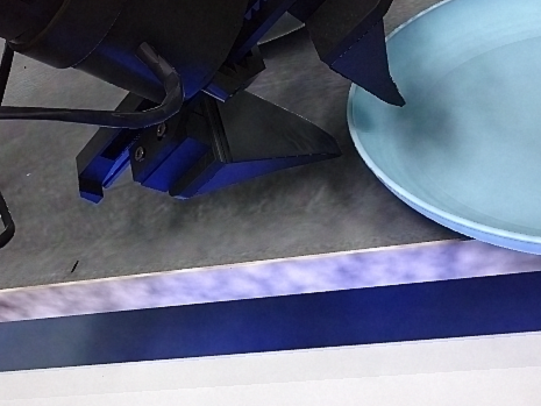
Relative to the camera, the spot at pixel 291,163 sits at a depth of 0.227 meters.
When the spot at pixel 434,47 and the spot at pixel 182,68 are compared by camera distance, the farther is the spot at pixel 434,47.
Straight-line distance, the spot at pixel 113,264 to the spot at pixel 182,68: 0.134 meters.
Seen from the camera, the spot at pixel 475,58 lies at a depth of 0.292 meters.
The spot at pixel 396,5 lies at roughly 0.370 meters from the camera.
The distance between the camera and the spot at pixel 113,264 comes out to 0.262 meters.
